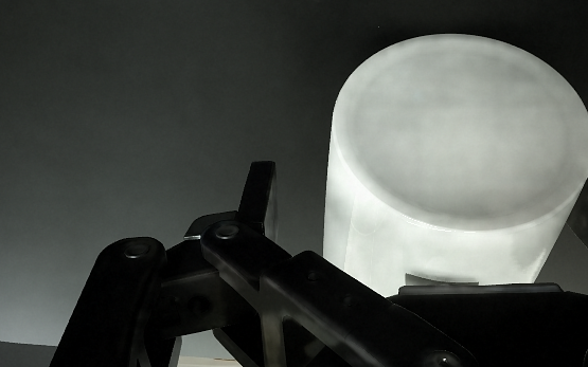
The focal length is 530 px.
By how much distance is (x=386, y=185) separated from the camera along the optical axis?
0.137m

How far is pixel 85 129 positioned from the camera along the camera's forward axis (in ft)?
0.705

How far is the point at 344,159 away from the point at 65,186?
173mm

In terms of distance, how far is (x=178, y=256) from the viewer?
11.8cm

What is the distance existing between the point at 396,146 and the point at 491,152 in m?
0.024

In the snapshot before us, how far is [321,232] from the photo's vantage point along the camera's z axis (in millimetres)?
300

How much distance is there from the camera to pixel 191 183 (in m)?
0.253

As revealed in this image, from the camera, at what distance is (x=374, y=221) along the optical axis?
0.458 ft

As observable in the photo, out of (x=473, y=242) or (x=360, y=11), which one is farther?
(x=360, y=11)

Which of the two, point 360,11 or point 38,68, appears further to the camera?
point 38,68

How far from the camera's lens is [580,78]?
0.585 feet

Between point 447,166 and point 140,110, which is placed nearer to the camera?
point 447,166

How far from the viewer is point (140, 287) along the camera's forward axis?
10.0cm

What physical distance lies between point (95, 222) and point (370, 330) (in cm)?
24.9

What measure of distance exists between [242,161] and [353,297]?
152mm

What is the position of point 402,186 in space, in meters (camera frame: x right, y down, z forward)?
(0.028, 0.001, 0.136)

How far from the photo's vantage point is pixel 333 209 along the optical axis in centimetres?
16.5

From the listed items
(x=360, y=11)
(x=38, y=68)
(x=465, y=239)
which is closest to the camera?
(x=465, y=239)

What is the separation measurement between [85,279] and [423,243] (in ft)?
1.048

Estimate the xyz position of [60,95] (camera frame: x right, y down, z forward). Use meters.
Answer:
(-0.085, -0.032, 0.196)

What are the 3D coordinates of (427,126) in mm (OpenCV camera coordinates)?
(37, -16, 146)

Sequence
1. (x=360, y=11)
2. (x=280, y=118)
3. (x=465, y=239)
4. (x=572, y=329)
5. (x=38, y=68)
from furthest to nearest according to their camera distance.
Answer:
(x=280, y=118) > (x=38, y=68) > (x=360, y=11) > (x=465, y=239) > (x=572, y=329)
